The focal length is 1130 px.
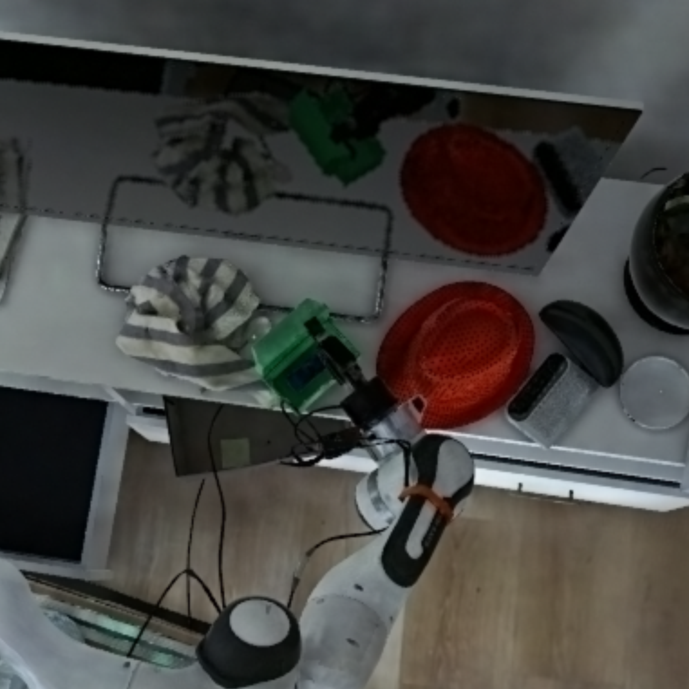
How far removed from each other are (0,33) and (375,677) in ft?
5.010

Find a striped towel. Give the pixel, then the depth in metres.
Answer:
(217, 297), 1.780 metres

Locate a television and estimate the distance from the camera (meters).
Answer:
(268, 178), 1.556 meters

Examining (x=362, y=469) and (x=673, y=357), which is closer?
(x=673, y=357)

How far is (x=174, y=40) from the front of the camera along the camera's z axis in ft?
5.677

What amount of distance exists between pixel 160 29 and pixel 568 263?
2.420 feet

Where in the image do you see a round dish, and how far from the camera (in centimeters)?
(650, 391), 180.8 centimeters

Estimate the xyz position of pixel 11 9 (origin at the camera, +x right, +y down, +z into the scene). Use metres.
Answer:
(-0.493, -0.495, 1.673)

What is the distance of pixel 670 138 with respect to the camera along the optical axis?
194.1 cm

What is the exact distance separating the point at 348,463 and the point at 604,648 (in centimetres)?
67.6

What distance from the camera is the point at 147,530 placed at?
235.1 centimetres

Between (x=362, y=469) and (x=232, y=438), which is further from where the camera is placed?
(x=362, y=469)

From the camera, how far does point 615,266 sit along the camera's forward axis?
6.096 ft

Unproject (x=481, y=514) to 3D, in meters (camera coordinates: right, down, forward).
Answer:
(0.287, 0.356, 2.372)

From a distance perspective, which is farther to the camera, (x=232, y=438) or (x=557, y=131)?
(x=232, y=438)

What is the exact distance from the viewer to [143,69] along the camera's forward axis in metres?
1.289

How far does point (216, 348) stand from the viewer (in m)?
1.764

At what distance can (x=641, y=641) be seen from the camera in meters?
2.322

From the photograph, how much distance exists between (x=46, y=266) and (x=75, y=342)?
0.454ft

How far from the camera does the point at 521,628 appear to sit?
2.323 meters
